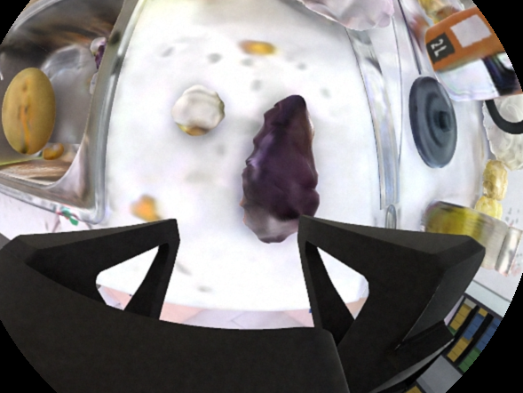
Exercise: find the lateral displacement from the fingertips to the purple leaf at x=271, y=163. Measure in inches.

right 0.9 inches

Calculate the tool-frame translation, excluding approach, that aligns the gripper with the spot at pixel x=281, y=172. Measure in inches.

right 1.2 inches / up 0.6 inches

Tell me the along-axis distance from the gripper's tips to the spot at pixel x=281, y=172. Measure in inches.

2.2 inches

